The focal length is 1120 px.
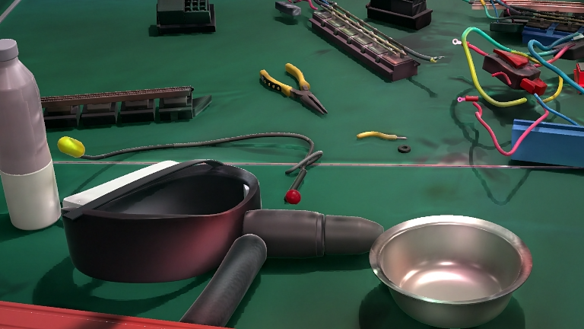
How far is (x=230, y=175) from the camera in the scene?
1.270m

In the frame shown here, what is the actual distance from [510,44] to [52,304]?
32.94 inches

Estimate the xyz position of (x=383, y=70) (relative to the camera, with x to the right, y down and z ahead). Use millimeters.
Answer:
(131, -134, 1600)

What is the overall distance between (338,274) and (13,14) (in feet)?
3.217

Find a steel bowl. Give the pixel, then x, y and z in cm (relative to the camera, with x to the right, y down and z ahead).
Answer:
(436,260), at (15.1, 10.1, 117.5)

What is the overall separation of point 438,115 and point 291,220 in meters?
0.382

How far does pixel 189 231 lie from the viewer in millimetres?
1154

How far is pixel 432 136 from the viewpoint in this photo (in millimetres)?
1447

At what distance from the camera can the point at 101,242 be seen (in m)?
1.140

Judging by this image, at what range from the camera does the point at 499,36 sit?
171.2cm

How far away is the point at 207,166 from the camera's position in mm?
1293

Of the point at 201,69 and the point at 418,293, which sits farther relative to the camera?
the point at 201,69

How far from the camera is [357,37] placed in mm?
1676

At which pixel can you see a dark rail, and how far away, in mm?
(372, 50), 1633 mm

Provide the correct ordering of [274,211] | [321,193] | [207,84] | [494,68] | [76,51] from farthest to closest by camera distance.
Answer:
[76,51] → [207,84] → [494,68] → [321,193] → [274,211]

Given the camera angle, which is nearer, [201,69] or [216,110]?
[216,110]

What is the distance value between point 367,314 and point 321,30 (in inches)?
28.68

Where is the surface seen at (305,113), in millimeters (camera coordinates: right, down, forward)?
(18, -70, 1528)

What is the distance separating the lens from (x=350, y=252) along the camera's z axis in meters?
1.199
